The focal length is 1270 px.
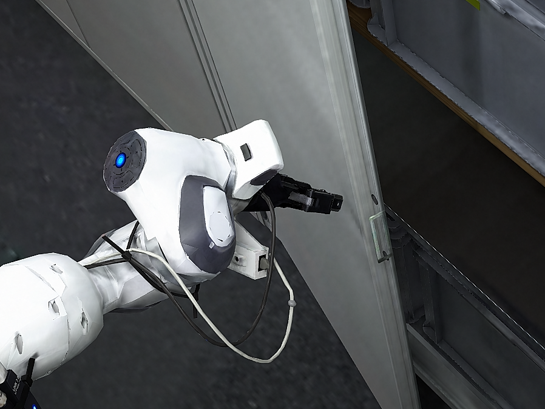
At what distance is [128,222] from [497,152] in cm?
100.7

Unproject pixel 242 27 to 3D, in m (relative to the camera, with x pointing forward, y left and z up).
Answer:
(1.734, 0.041, 0.241)

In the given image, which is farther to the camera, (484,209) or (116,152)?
(484,209)

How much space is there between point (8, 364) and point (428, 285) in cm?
129.9

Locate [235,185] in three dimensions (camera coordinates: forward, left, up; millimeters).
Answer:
(1463, 42, 22)

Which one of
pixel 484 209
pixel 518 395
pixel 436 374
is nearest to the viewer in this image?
pixel 484 209

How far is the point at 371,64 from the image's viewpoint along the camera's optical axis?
2.292m

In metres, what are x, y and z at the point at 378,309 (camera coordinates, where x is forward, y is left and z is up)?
(1.860, -0.155, -0.154)

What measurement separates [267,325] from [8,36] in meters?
1.071

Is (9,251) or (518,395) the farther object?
(9,251)

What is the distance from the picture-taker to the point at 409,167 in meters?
2.171

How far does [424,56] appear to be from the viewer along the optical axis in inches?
63.07

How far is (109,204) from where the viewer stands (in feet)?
9.501

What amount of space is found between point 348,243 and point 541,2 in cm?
63.4

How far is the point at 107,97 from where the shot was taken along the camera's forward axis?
10.000 feet

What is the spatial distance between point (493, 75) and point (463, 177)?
2.237 ft

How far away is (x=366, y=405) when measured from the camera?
255.6 cm

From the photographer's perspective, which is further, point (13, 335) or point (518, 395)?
point (518, 395)

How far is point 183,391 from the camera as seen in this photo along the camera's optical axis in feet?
8.649

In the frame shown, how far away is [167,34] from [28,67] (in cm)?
86.5

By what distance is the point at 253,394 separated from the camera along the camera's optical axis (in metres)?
2.607

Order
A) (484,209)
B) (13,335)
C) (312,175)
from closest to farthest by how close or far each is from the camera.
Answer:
1. (13,335)
2. (312,175)
3. (484,209)

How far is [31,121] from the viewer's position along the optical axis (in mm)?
3050
